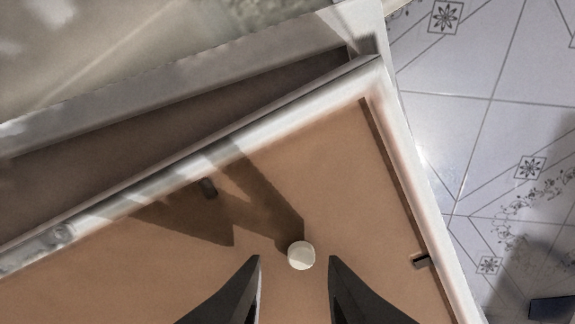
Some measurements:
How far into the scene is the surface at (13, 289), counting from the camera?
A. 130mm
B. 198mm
A. 130mm

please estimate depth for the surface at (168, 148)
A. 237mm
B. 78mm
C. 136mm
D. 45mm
C. 136mm

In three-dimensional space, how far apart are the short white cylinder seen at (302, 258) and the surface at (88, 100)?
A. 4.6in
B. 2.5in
A. 4.6in

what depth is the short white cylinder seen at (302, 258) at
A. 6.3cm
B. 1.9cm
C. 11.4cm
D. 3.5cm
C. 11.4cm

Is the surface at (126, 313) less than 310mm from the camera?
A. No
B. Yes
B. Yes

